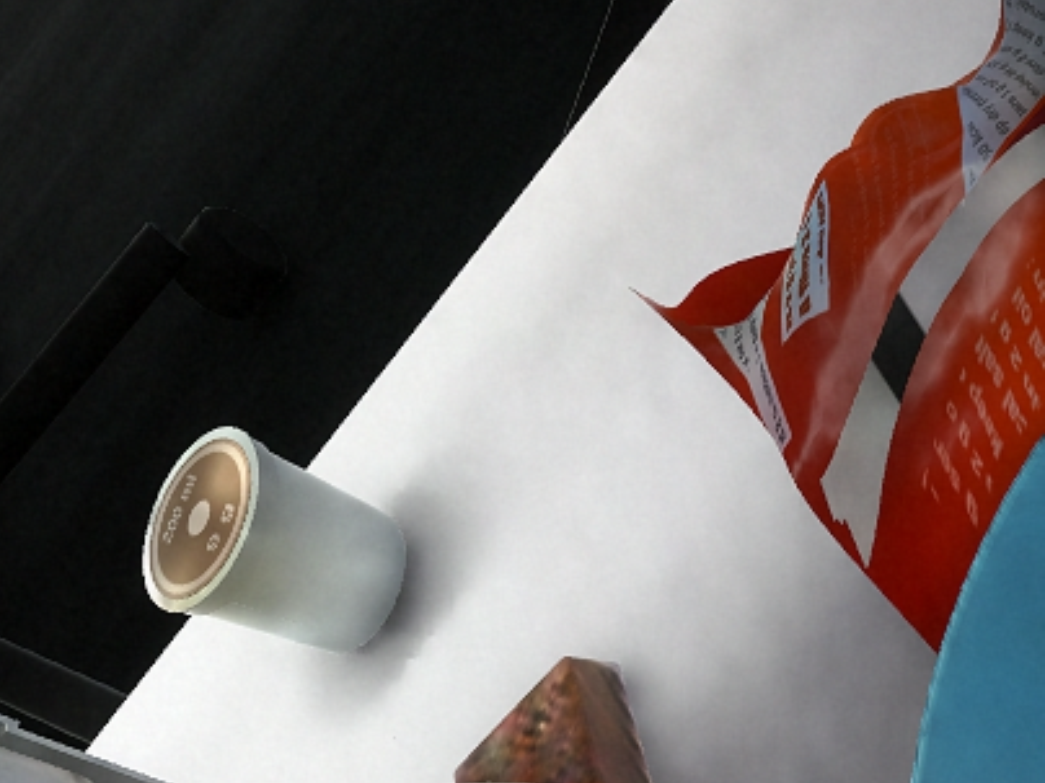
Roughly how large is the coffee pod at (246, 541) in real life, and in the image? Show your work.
Actual size ≈ 5.8 cm
Edge pixels: (157, 497), (390, 613)
Size in pixels = sqrt((390 - 157)^2 + (613 - 497)^2) = 260 px
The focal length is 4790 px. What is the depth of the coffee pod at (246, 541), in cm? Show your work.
Distance from the camera = focal length * actual size / size in pixels = 4790 * 5.8 / 260 = 106.9 cm
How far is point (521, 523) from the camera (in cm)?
103.7
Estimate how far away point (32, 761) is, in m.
0.96
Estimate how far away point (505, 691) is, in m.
1.02
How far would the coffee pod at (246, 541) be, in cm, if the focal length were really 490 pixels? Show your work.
Distance from the camera = focal length * actual size / size in pixels = 490 * 5.8 / 260 = 10.9 cm
